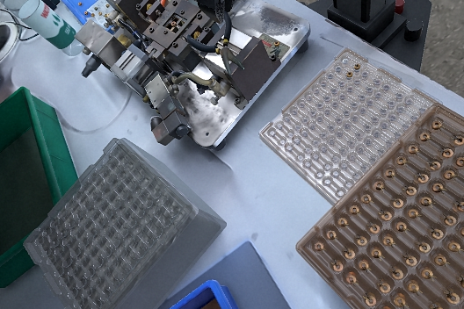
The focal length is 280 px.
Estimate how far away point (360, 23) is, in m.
0.916
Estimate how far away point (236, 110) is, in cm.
49.6
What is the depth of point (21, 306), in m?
0.559
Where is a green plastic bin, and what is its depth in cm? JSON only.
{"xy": [13, 169], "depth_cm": 68.0}
